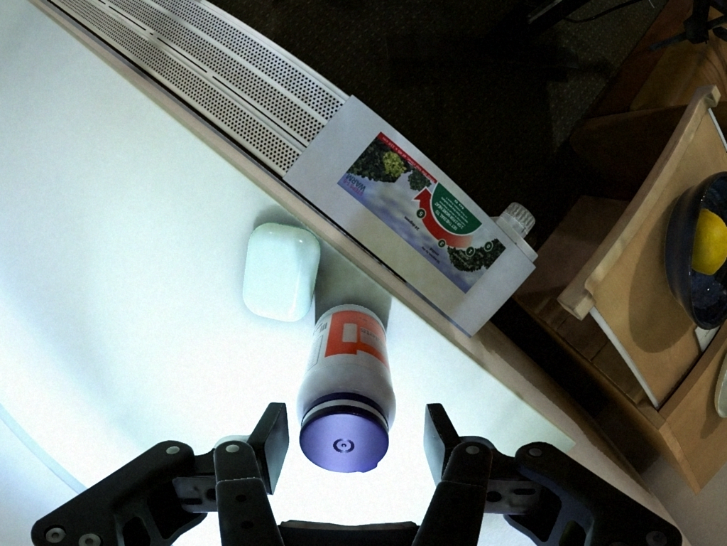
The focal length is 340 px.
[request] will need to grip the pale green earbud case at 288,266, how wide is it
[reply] 44 millimeters
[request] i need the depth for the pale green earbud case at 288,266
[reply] 196 millimeters
